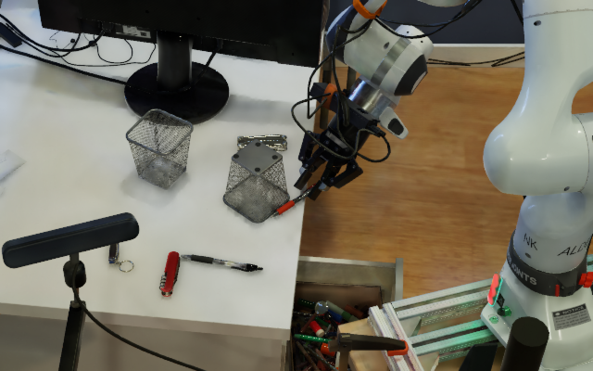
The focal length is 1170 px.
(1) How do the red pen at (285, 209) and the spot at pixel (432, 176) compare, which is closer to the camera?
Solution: The red pen at (285, 209).
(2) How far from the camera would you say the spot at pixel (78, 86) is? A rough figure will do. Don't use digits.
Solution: Two hundred thirty-seven centimetres.
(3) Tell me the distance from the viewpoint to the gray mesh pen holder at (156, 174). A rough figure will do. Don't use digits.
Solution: Two hundred fifteen centimetres.
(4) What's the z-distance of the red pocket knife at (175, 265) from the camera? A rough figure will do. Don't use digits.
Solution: Two hundred three centimetres.
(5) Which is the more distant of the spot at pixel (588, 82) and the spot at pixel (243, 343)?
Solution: The spot at pixel (243, 343).
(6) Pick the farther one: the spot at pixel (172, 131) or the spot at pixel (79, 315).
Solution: The spot at pixel (172, 131).
